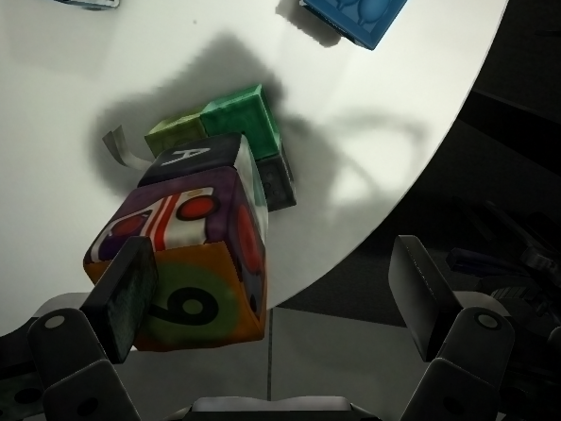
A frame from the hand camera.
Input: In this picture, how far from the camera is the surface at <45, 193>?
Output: Roughly 39.0 cm.
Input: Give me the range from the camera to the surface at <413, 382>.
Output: Roughly 126.4 cm.
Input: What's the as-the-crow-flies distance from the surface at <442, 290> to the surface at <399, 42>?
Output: Roughly 28.9 cm.
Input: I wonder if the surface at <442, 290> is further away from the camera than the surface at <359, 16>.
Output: No.
